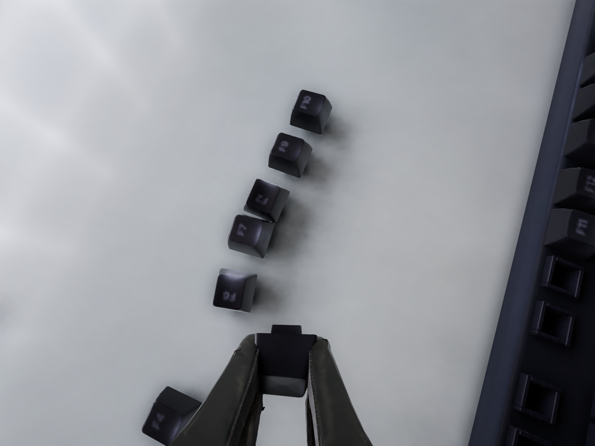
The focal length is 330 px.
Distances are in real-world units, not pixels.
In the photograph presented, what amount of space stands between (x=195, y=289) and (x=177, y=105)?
99mm

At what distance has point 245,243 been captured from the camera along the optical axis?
142 mm

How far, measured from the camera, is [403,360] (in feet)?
0.47

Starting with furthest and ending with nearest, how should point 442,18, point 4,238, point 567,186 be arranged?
point 442,18 → point 4,238 → point 567,186

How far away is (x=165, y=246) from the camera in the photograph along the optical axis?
15.9cm

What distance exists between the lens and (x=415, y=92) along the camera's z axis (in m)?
0.18

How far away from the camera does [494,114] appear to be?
0.566 feet

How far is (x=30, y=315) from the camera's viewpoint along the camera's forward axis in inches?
6.00

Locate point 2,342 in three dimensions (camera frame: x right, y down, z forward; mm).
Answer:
(-135, 55, 150)

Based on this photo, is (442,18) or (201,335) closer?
(201,335)

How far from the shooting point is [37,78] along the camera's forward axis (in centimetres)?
18.4

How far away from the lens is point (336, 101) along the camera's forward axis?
0.579ft

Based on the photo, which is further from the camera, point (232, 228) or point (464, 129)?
point (464, 129)

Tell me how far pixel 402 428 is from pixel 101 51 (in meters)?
0.25

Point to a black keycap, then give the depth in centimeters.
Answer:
(566, 229), 12.7 centimeters

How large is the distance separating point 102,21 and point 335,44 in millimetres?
138

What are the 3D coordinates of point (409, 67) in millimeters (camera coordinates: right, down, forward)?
(62, -86, 181)

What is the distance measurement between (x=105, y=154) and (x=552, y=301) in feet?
0.71
